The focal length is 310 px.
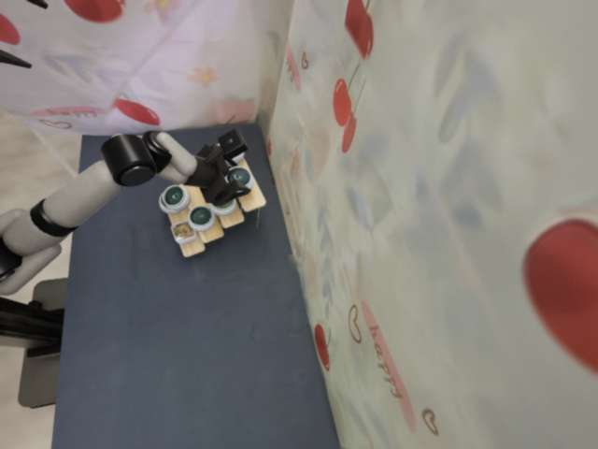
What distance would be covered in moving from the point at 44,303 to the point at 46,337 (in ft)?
0.99

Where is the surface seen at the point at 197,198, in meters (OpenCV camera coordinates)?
(-0.265, -0.067, 0.800)

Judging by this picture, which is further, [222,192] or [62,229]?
[222,192]

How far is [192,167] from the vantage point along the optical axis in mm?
540

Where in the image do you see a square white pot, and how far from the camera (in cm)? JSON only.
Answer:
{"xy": [184, 232], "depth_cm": 76.3}

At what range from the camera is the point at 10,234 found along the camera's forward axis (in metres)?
0.48

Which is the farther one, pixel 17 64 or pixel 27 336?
pixel 27 336

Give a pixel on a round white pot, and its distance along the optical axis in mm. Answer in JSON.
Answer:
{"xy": [198, 216], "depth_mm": 748}

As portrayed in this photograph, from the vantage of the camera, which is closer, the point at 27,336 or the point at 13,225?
the point at 13,225

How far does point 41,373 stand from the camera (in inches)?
44.56

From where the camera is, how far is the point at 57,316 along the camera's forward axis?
1070mm

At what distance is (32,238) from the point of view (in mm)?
478

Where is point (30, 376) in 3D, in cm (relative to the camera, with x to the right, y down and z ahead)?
(-98.7, 55.8, 112.3)

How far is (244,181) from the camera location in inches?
26.26

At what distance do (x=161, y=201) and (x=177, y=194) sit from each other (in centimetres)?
6.6

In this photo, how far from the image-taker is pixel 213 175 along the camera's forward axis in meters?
0.58

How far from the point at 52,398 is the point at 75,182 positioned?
1.11m

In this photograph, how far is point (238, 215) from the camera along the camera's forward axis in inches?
29.58

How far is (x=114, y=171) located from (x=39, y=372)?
115.8cm
